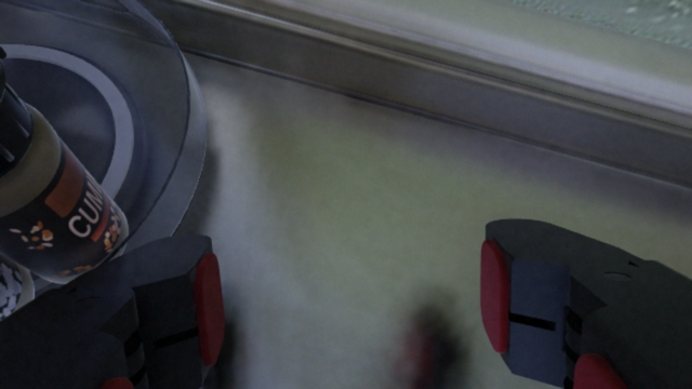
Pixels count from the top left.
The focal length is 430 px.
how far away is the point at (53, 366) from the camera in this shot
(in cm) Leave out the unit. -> 7.9
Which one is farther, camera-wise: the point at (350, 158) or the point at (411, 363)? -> point at (350, 158)
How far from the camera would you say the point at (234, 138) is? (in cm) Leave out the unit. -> 23.7
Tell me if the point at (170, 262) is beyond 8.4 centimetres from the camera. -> Yes.
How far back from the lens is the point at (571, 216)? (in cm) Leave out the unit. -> 23.7
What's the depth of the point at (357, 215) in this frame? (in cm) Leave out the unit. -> 22.4
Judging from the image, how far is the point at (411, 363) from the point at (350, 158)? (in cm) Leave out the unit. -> 11.0
